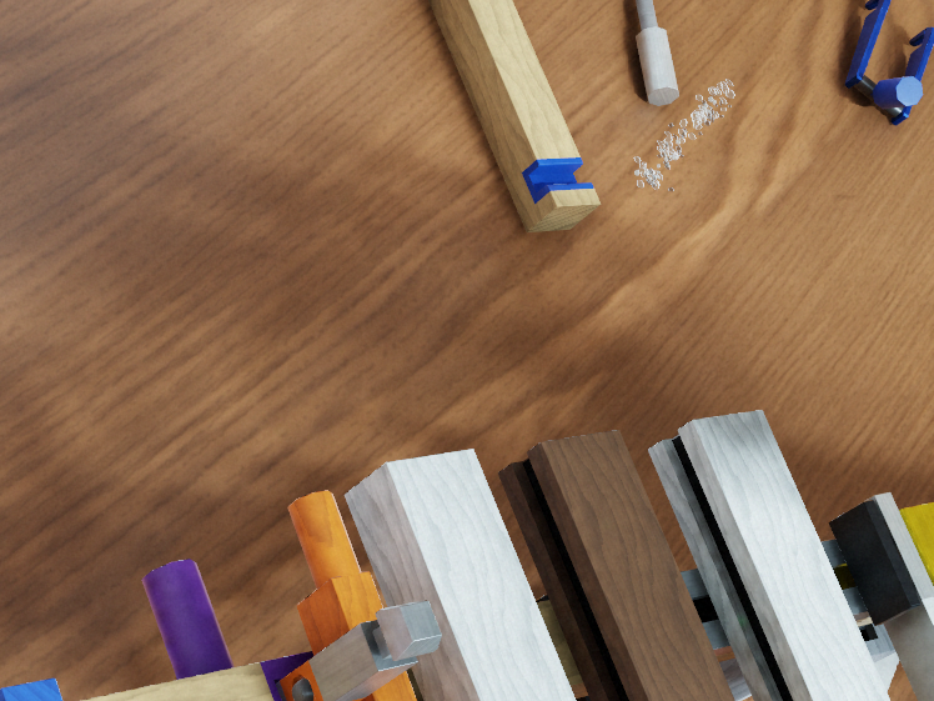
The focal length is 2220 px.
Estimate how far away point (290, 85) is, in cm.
82.9
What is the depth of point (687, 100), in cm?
95.5
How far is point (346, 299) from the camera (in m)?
0.797
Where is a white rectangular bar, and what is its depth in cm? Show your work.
Position in the image: (500, 631)
Endpoints: (414, 675), (544, 623)
Apparent span = sqrt((544 - 414)^2 + (675 - 623)^2) = 140 px
Physical span: about 3.5 cm
Depth = focal length * physical span / apparent span = 2220 * 3.5 / 140 = 55.5 cm
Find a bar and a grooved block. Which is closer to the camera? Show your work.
Bar: at (546, 181), depth: about 86.1 cm
Grooved block: at (779, 546), depth: about 61.9 cm
Compare the depths: 61.9 < 86.1
Closer to the camera: grooved block
